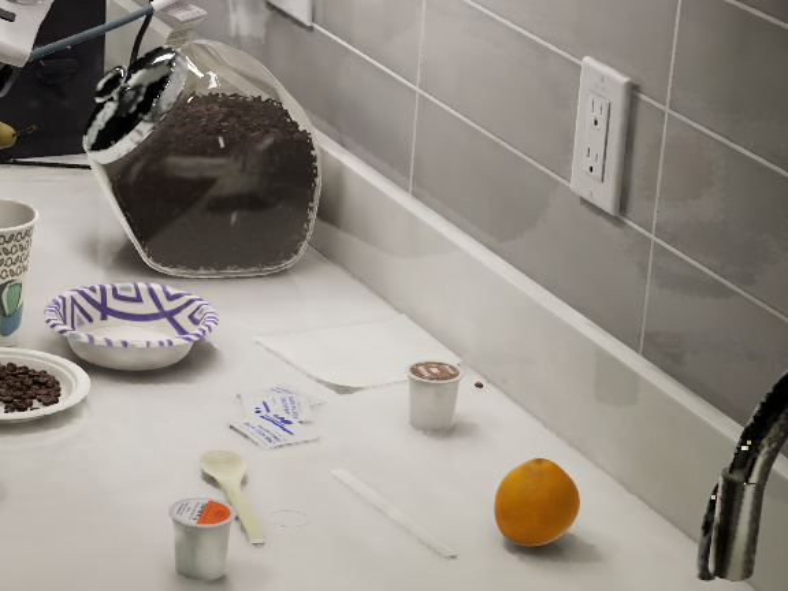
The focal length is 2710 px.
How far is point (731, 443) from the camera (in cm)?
200.1
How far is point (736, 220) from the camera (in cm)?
199.9
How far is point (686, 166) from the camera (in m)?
2.053
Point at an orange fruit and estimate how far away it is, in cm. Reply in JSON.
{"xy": [539, 513], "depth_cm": 201.0}
